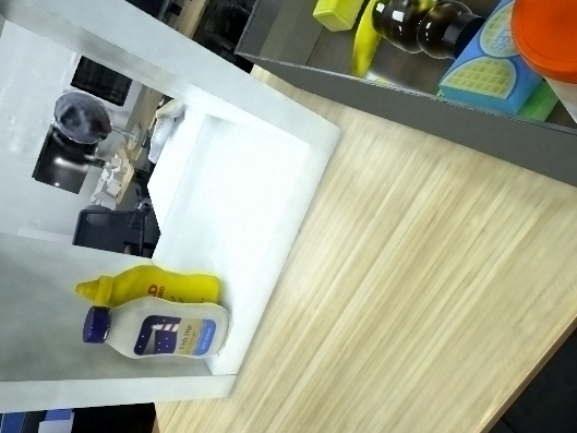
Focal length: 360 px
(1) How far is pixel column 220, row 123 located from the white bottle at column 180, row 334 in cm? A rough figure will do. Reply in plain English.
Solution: approx 40cm
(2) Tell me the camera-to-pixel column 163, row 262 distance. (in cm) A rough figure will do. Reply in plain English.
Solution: It's 74cm away.
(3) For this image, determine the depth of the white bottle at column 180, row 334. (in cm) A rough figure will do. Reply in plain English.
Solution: Somewhere near 45cm.
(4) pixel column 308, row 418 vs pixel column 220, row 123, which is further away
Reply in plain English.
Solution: My answer is pixel column 220, row 123.
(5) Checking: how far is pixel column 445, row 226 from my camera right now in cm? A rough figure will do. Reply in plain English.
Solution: Close to 33cm.
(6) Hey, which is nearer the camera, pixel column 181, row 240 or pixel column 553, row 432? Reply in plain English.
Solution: Closer: pixel column 181, row 240
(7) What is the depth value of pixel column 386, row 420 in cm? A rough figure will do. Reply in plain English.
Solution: 33cm from the camera.
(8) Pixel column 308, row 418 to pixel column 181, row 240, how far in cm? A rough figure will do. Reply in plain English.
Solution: That's roughly 42cm.
